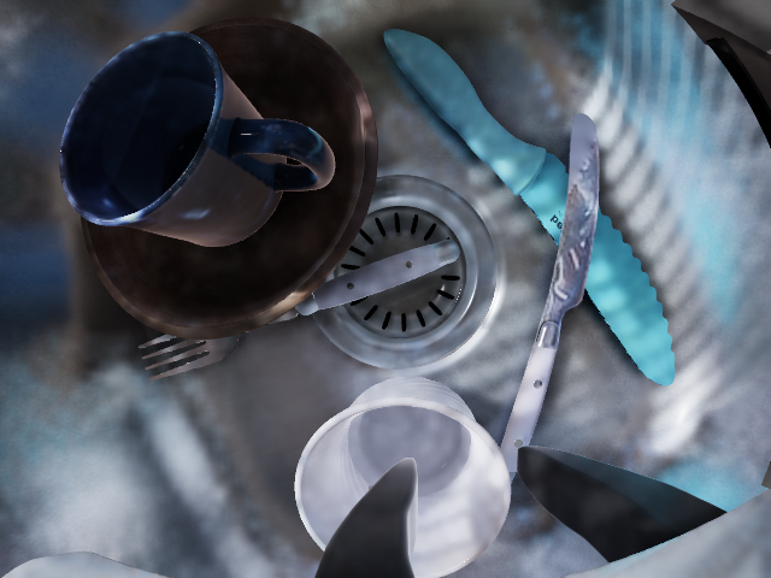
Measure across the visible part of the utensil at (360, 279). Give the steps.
Real size: about 1.6 cm
Opposite edges: (357, 268), (367, 296)
Size in pixels = sqrt((367 - 357)^2 + (296 - 268)^2) = 30 px
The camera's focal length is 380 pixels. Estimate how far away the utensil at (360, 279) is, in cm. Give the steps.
Distance = focal length * real size / size in pixels = 380 * 1.6 / 30 = 20.3 cm
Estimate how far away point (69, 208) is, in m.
0.172
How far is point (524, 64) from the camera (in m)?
0.201
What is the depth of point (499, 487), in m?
0.122
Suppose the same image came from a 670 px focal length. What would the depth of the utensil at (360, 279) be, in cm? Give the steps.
Distance = focal length * real size / size in pixels = 670 * 1.6 / 30 = 35.7 cm
